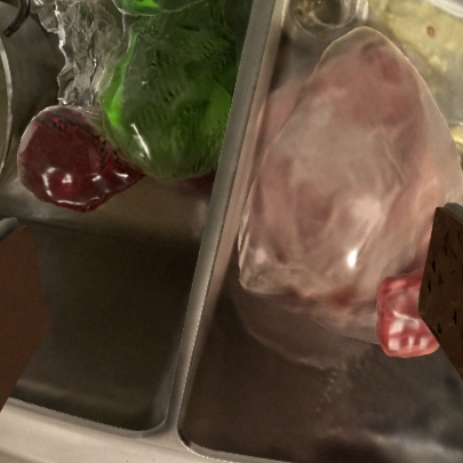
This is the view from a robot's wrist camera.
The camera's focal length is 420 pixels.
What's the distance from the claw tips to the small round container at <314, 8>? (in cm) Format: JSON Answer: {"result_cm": 39.3}
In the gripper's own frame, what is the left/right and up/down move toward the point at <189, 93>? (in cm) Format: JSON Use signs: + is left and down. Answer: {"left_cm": 3.3, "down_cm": -2.6}
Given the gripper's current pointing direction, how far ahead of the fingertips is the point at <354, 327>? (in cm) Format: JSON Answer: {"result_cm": 21.2}
